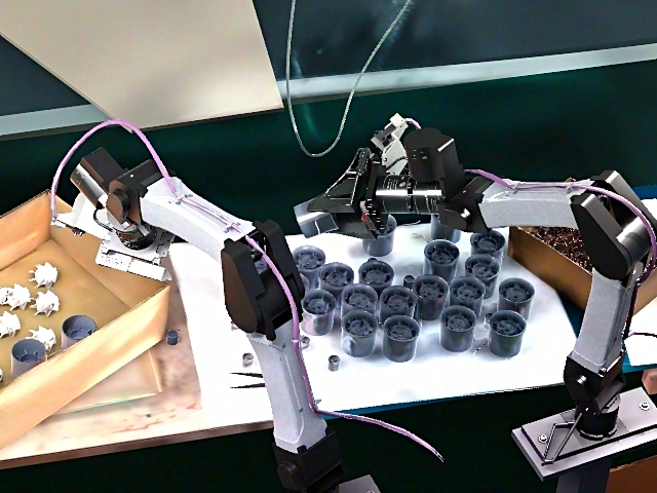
1. What is the depth value of pixel (618,399) in feet? Format: JSON
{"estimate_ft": 10.9}
2. Quick check: how far is pixel (84,198) from pixel (107,353) in feet? Format: JSON
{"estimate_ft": 0.8}
3. Report the depth value at pixel (84,309). Measure in feet. Format: JSON
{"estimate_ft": 11.5}
4. What depth does the camera see pixel (107,353) at in feet? Format: JSON
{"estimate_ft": 11.1}
5. Camera distance of pixel (84,198) in feet? Format: JSON
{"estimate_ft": 10.7}
6. the camera and pixel (488,283) more than 5.9 feet apart? Format: JSON
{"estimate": true}
7. Does the gap between the lens and pixel (601,418) exceed 5 feet? Format: JSON
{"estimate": true}
